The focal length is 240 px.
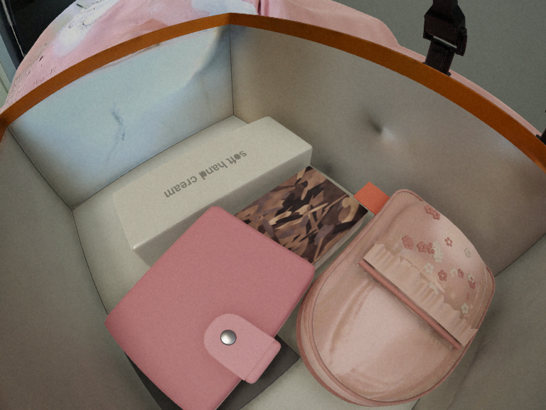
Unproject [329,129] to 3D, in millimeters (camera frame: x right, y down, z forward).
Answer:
(41, -55, 170)

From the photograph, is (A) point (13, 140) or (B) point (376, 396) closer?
(B) point (376, 396)

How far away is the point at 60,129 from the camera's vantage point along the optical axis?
127mm

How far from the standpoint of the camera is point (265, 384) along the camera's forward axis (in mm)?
90

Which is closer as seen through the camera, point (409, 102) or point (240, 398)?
point (240, 398)

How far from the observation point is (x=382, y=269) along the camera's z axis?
0.10 m

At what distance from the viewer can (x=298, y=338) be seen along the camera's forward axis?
4.04 inches

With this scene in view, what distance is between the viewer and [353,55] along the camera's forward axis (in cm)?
12.0

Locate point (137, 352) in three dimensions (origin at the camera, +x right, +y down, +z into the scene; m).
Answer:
(-0.060, 0.065, 0.083)

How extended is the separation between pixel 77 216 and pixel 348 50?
0.807 ft

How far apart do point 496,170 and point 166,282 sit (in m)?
0.18

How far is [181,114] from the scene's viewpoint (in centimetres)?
20.7

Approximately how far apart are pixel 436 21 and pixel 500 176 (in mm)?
408

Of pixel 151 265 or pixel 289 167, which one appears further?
pixel 289 167

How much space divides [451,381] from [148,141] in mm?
285

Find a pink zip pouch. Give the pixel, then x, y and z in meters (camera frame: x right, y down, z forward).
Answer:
(426, 292), at (0.066, 0.038, 0.086)

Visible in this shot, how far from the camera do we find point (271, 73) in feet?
0.59

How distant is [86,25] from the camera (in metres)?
0.23

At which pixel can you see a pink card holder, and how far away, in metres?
[173,319], 0.094 metres

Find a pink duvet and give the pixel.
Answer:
(55, 33)
